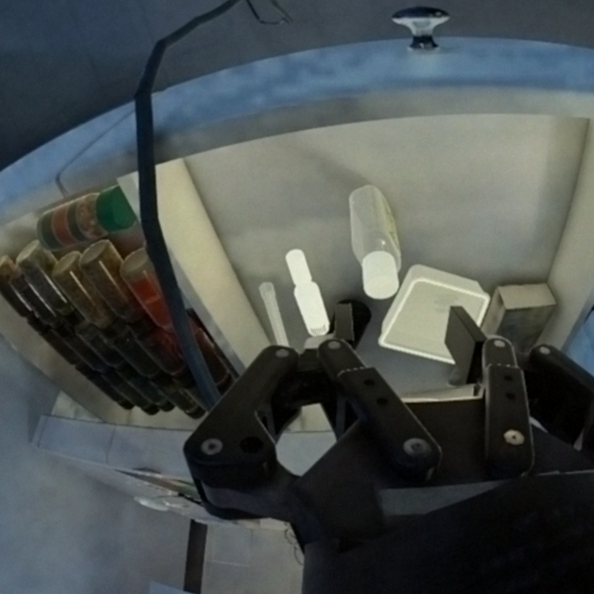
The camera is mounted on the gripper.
Prompt: Of the two, pixel (105, 153) and the white bottle at (318, 321), which one is farther back?
Response: That would be the white bottle at (318, 321).

Prompt: Of the two, pixel (235, 130) and pixel (176, 371), which one is farther back?
Response: That would be pixel (176, 371).

Prompt: Of the two, pixel (32, 510) and pixel (21, 95), which one is farther back?
Response: That would be pixel (21, 95).

Prompt: Of the two, pixel (473, 461) and pixel (212, 323), which one is farther back?
Response: That would be pixel (212, 323).

